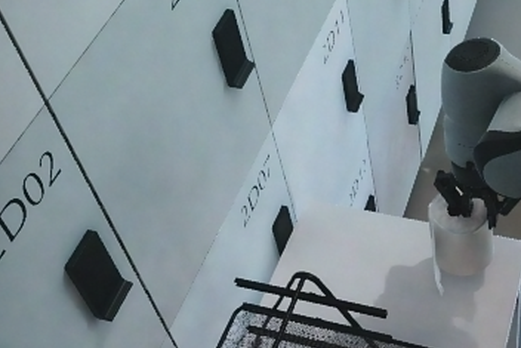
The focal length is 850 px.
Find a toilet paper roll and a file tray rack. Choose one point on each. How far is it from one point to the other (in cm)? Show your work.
Toilet paper roll: pixel (464, 246), depth ≈ 129.2 cm
File tray rack: pixel (329, 301), depth ≈ 114.4 cm
Difference across the image ≈ 20.6 cm
Depth difference = 129.2 - 114.4 = 14.8 cm
Distance = √(difference across the image² + depth difference²) = √(20.6² + 14.8²) = 25.4 cm
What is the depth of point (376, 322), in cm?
135.8
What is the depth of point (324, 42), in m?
1.569
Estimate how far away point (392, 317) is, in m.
1.360
